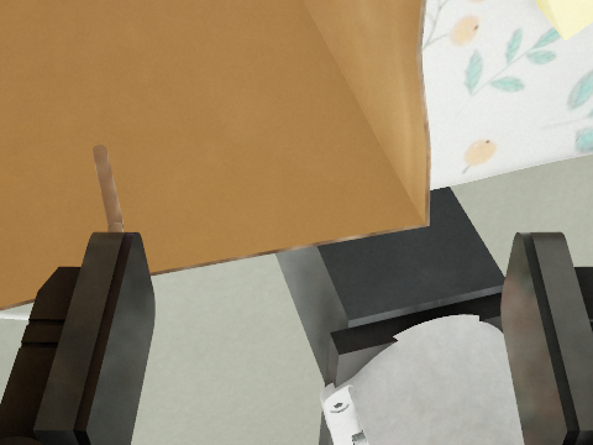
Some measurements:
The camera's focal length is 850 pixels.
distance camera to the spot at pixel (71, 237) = 7.2 inches
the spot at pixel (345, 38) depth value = 8.0 inches
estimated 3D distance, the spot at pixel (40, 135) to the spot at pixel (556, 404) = 6.2 inches
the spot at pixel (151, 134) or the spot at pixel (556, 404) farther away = the spot at pixel (151, 134)
